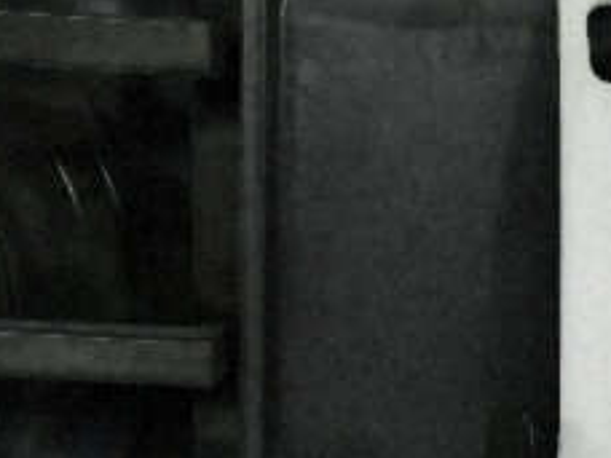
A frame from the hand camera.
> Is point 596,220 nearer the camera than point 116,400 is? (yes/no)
Yes.
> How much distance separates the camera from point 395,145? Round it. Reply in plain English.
From the lens, point 395,145 is about 8 inches away.
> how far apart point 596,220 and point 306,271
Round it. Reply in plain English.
Taking depth into account, point 596,220 and point 306,271 are 2 inches apart.
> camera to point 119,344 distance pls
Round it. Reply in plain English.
Point 119,344 is at a depth of 8 inches.
